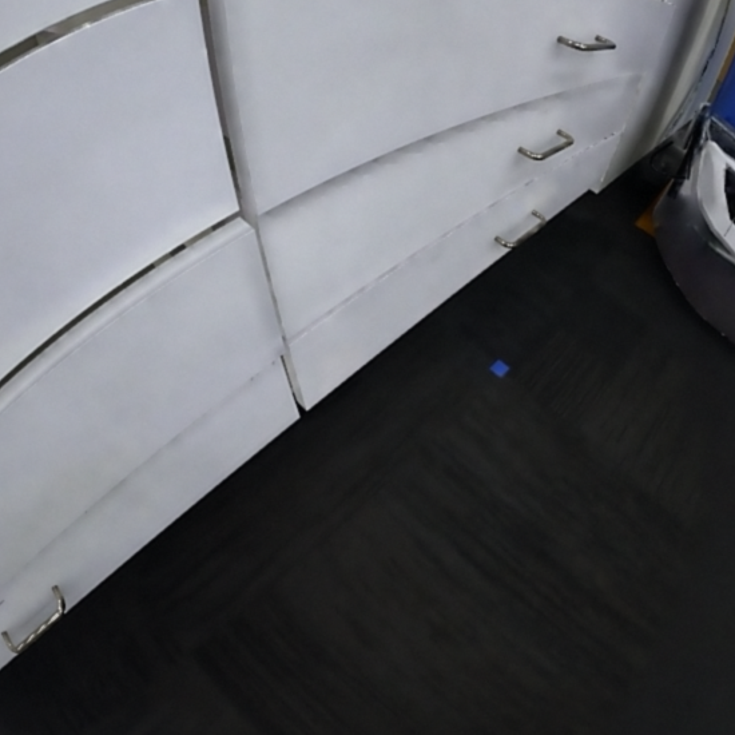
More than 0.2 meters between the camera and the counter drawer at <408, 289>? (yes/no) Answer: yes
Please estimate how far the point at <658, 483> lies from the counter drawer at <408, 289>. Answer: Looks like 0.483 meters.
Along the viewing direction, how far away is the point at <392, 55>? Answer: Somewhere near 0.212 meters.
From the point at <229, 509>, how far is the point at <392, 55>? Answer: Best guess: 0.532 meters.
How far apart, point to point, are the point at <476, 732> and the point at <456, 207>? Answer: Straight line: 0.613 meters.
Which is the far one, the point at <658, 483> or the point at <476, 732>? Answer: Looks like the point at <658, 483>.
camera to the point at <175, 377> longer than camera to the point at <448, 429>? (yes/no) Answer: no
